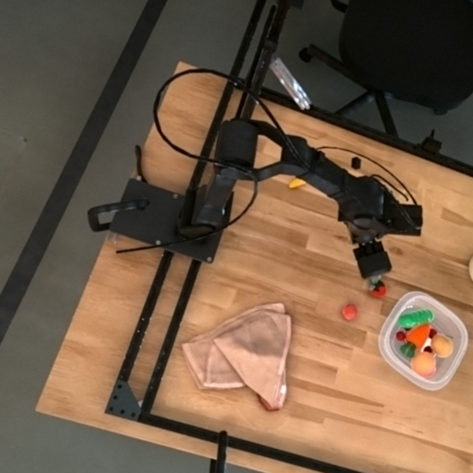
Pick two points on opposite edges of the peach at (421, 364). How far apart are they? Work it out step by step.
Physical size ≈ 5.0 cm
Edges: (410, 364), (435, 364)
Size in the image = 435 - 410 = 25 px
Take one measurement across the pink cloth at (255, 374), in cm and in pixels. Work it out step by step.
Physical size ≈ 19.9 cm
Edges: (228, 319), (273, 410)
Size in the image = sqrt((273 - 228)^2 + (410 - 319)^2) = 102 px
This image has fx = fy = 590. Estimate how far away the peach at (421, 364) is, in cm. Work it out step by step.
Distance from the camera = focal length * physical size / size in the image = 590 * 5.0 / 25 = 118.0 cm
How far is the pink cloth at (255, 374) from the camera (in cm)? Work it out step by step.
Distance from the camera = focal length * physical size / size in the image = 590 * 19.9 / 102 = 115.1 cm
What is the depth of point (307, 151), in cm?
87.0
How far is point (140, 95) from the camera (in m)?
2.130
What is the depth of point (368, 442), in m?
1.194
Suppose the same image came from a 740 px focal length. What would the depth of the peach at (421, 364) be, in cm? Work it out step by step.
Distance from the camera = focal length * physical size / size in the image = 740 * 5.0 / 25 = 148.0 cm
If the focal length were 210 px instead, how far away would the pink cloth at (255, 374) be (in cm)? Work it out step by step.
Distance from the camera = focal length * physical size / size in the image = 210 * 19.9 / 102 = 41.0 cm
